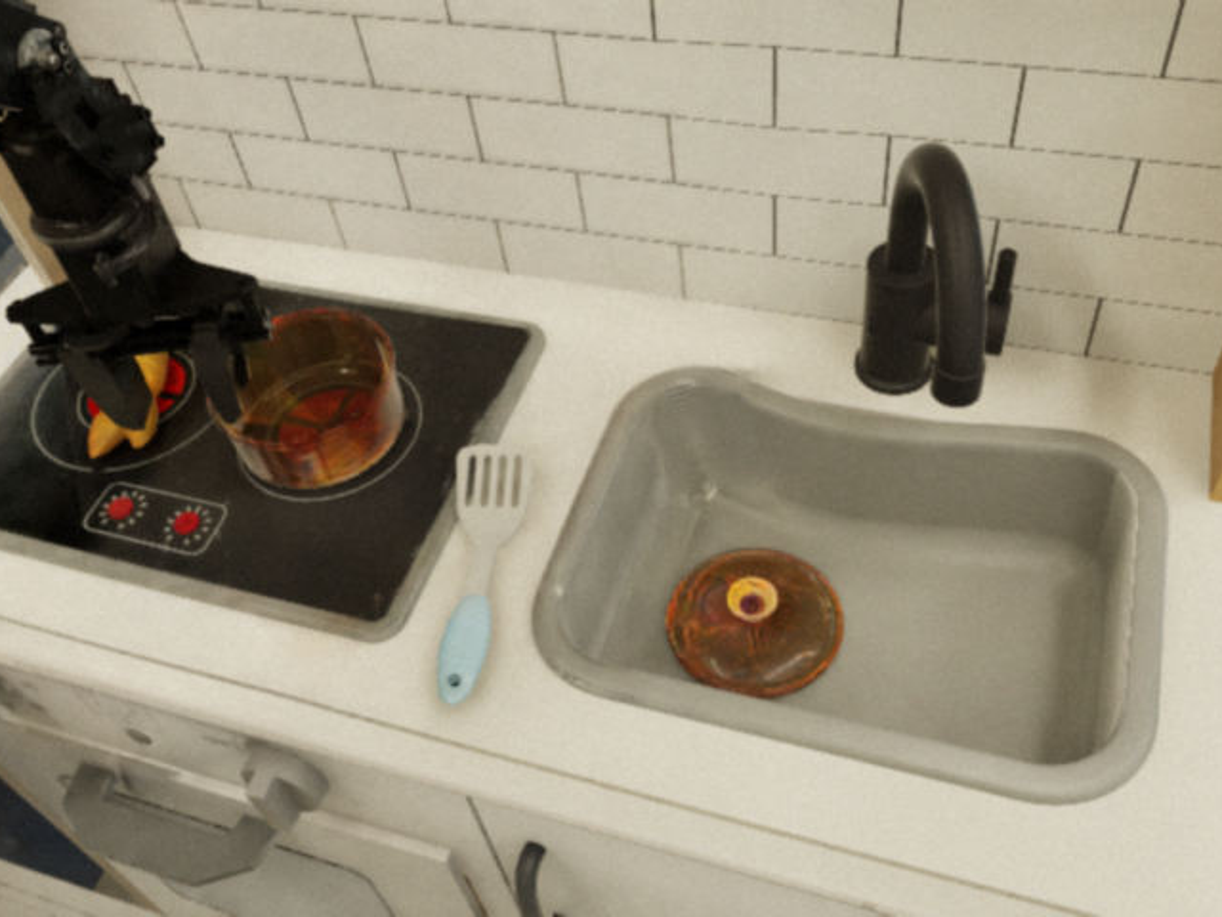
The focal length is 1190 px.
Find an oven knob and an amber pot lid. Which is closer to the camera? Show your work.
Oven knob: at (275, 782), depth ≈ 49.6 cm
Amber pot lid: at (728, 639), depth ≈ 54.7 cm
Depths: 49.6 < 54.7
Closer to the camera: oven knob
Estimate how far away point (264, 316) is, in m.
0.492
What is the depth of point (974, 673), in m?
0.534
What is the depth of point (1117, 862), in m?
0.410
